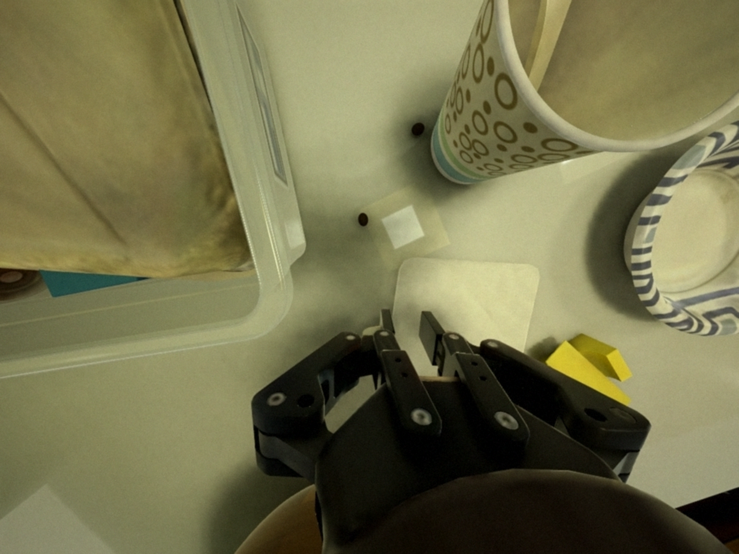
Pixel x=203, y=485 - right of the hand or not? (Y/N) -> N
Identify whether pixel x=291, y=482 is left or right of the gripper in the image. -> left
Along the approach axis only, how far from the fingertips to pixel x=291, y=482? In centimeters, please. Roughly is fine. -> about 2 cm
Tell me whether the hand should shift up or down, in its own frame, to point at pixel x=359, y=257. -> up
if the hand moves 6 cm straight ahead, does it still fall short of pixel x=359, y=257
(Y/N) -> N
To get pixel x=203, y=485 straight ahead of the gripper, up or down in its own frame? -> down
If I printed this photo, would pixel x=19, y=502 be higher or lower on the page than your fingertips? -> lower
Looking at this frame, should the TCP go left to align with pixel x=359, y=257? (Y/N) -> Y
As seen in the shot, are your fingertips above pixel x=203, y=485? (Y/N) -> Y
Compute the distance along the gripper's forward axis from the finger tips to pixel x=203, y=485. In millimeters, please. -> about 20 mm
